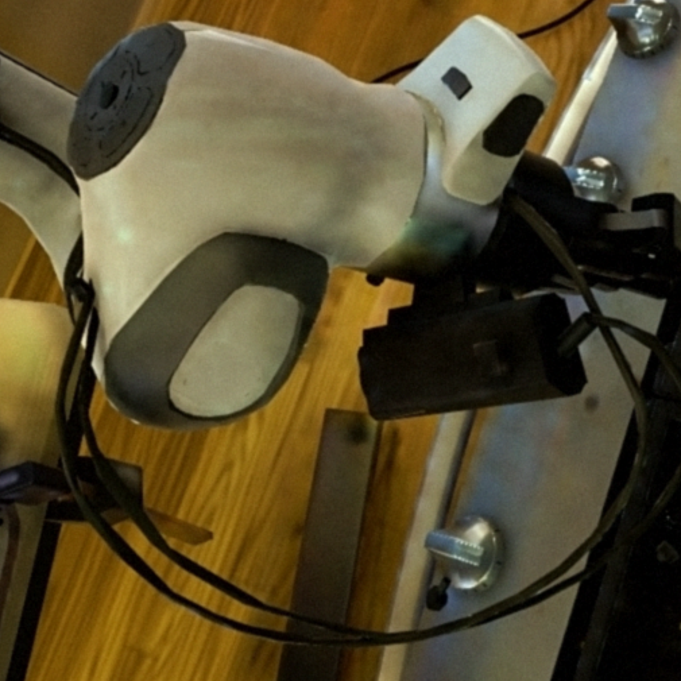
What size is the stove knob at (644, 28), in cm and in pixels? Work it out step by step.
Actual size ~ 4.4 cm
Edges: (616, 34), (679, 21)
Size in pixels = sqrt((679 - 616)**2 + (34 - 21)**2) = 64 px
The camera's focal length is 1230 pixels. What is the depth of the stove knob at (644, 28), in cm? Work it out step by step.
Distance from the camera = focal length * actual size / size in pixels = 1230 * 4.4 / 64 = 84.6 cm
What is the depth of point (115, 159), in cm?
47.7
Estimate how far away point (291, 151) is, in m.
0.50
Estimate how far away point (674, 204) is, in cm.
61.0
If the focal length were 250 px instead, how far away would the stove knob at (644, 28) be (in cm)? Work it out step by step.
Distance from the camera = focal length * actual size / size in pixels = 250 * 4.4 / 64 = 17.2 cm
